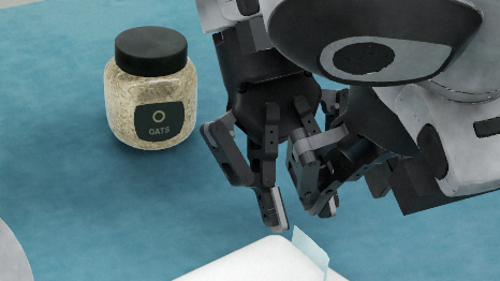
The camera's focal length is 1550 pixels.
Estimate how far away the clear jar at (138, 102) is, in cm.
143.2
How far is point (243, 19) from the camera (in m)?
1.23
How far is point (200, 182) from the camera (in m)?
1.41
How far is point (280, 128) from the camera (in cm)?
127.9
